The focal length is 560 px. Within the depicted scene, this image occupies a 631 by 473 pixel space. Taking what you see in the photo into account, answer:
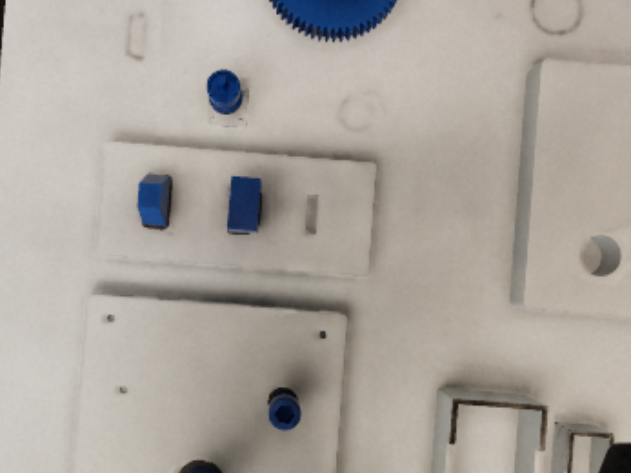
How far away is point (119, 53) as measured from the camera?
0.799 feet

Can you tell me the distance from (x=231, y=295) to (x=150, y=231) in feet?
0.146

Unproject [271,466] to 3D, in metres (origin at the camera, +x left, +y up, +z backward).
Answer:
(0.020, -0.097, -0.230)

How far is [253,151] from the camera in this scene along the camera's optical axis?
9.69 inches

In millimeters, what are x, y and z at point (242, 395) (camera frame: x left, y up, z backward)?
(32, -68, -230)

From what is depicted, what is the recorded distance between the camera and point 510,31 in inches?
10.22

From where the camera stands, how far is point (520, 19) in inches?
10.25

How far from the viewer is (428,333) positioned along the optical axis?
248 millimetres

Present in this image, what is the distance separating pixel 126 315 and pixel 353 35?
156 millimetres

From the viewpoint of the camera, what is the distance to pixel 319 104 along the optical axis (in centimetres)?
25.0

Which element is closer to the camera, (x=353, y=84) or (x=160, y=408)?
(x=160, y=408)

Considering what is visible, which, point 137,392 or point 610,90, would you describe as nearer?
point 137,392

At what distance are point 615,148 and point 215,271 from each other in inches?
6.96

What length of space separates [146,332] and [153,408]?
32 millimetres

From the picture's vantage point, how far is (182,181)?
0.768 ft

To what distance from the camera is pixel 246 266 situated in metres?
0.234
